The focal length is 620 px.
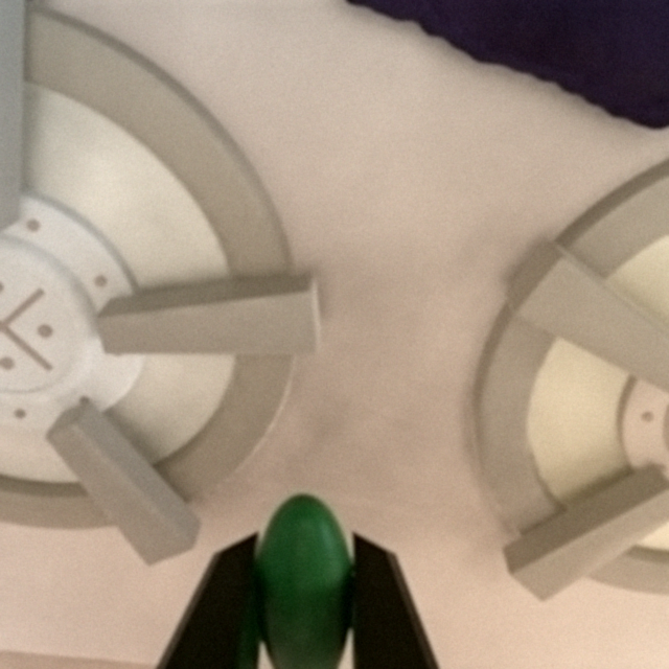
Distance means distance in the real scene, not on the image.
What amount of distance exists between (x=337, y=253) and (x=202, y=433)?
0.058m

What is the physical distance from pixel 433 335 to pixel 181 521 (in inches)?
3.08

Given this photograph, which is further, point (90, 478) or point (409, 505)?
point (409, 505)

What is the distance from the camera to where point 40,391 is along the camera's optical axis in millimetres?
144

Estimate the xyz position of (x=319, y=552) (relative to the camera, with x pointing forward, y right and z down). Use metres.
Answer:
(0.112, -0.003, 0.039)

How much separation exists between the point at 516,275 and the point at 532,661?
0.136m

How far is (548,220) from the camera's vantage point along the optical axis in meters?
0.134

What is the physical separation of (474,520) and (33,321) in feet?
0.407

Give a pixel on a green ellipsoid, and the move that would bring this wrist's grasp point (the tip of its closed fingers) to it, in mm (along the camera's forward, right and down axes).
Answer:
(318,627), offset (-18, 3, 3)

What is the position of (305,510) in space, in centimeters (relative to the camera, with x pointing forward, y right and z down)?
(11.3, -0.5, 3.2)

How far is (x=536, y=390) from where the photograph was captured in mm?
152

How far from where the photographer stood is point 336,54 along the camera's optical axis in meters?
0.119

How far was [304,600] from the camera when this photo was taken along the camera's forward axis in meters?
0.114

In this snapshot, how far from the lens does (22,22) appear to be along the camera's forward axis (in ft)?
0.359

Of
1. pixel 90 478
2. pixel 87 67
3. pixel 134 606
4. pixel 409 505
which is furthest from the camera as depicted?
pixel 134 606

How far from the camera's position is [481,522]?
0.174 metres

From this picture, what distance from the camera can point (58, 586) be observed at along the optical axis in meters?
0.190

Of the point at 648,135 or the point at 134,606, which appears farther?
the point at 134,606
